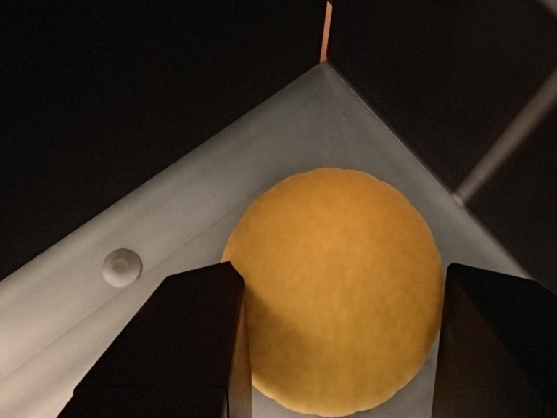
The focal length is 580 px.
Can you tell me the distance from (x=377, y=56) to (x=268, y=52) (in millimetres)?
19

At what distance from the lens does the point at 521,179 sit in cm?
8.6

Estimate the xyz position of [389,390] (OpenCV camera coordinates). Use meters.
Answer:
(0.014, 0.022, 0.072)

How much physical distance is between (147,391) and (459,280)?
0.036m

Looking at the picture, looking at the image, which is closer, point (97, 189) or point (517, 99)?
point (517, 99)

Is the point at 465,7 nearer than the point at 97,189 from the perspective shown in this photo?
Yes

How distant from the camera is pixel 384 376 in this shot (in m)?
0.065

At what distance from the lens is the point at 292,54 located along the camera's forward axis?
0.345 feet

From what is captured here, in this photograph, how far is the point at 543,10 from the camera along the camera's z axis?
64 mm

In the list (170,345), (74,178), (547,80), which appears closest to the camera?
(170,345)

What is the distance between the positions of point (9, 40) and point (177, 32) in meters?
0.023

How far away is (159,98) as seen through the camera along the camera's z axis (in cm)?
8.8

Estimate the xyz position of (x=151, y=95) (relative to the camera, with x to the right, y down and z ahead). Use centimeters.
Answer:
(-1.9, -1.7, 8.6)

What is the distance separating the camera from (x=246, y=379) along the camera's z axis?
62mm

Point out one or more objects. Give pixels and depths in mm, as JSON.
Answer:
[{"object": "yellow egg-shaped toy", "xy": [355, 281], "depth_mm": 52}]

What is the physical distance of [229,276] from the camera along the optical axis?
60 millimetres

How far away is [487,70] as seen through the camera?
7.8 cm
